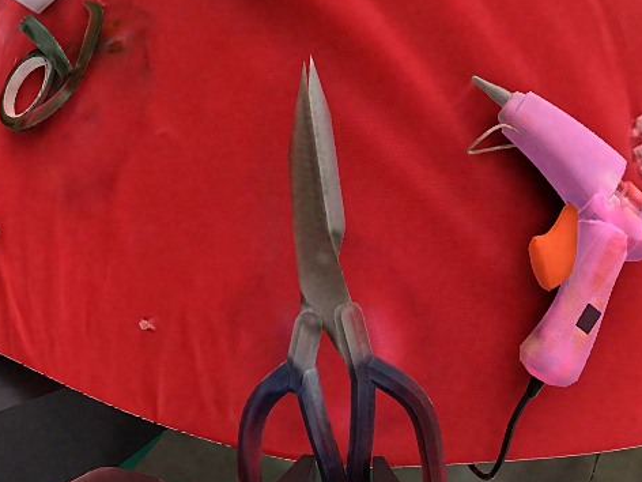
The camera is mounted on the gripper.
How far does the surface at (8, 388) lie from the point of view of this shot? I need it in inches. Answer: 9.2 in
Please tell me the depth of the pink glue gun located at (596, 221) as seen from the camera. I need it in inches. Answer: 5.7 in
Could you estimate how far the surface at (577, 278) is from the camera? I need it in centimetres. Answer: 14.8 cm
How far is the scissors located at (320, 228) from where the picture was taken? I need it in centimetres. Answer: 13.3 cm
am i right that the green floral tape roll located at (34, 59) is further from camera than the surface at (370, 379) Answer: Yes
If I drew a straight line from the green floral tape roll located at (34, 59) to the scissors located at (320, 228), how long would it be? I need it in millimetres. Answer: 242 mm
